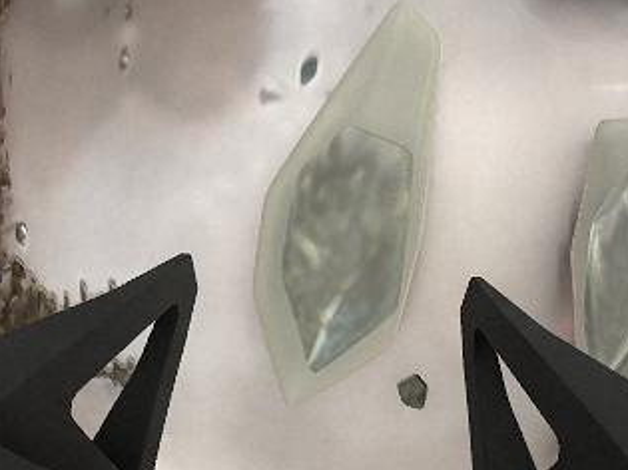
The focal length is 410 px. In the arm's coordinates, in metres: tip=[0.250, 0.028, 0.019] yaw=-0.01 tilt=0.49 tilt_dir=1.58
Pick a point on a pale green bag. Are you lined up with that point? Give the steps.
Pale green bag: at (365, 232)
Spot straight below the gripper: (333, 260)
Offset right in the picture ~ 0.011 m
Offset up in the picture ~ 0.011 m
Picture right, in the arm's axes = (cos(yaw), sin(yaw)) = (cos(-0.01), sin(-0.01)) = (1.000, -0.010)
Picture up, in the arm's axes = (-sin(yaw), cos(yaw)) = (0.010, 1.000)
Move = offset right * picture right + offset up * picture up = 0.011 * (1.000, -0.010) + 0.011 * (0.010, 1.000) = (0.011, 0.011) m
Goal = tip + move = (0.250, 0.028) + (0.011, 0.011) = (0.261, 0.039) m
Length of the move = sqrt(0.011**2 + 0.011**2) = 0.016 m
Lined up (within 0.02 m)? 0.016 < 0.02, so yes
